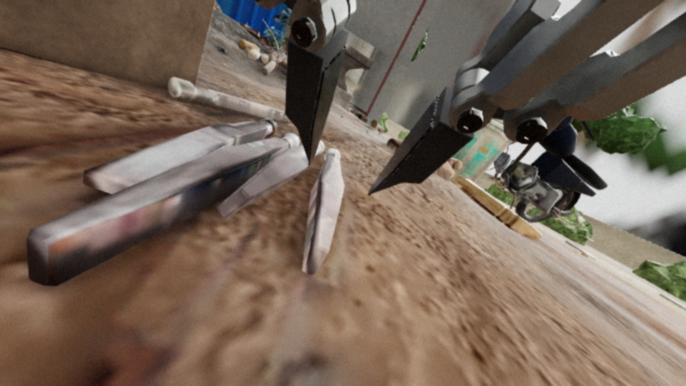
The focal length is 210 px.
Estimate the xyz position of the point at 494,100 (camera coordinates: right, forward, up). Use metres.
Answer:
(0.032, 0.045, 0.020)

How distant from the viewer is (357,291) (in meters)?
0.093

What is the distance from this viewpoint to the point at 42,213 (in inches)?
2.40

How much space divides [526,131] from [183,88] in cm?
27.6

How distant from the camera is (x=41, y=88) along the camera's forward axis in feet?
0.390

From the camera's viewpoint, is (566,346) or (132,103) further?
(132,103)

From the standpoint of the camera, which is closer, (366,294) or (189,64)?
(366,294)

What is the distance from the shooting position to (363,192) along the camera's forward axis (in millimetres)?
233

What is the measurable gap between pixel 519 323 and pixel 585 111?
0.509ft

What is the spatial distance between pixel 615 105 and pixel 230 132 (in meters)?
0.160

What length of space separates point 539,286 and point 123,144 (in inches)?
14.68

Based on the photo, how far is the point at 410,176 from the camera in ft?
0.263

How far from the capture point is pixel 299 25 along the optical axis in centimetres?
4.9

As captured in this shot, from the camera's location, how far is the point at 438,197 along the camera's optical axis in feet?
1.243

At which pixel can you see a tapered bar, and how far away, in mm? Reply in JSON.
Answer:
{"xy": [331, 183], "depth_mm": 152}

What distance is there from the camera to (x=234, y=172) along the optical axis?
0.102 meters

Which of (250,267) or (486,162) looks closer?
(250,267)

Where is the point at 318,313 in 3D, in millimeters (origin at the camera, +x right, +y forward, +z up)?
(-9, 75, -43)
